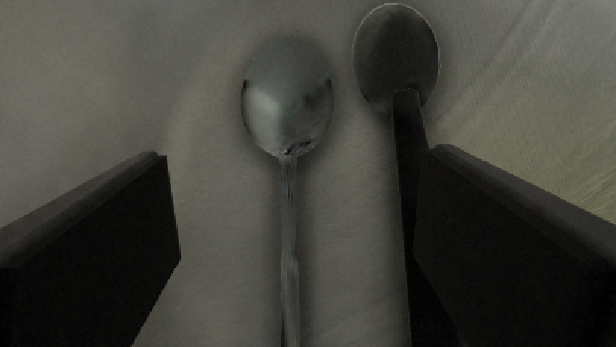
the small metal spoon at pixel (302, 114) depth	147mm.
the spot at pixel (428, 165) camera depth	84mm.
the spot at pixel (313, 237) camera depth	136mm.
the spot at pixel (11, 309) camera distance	38mm.
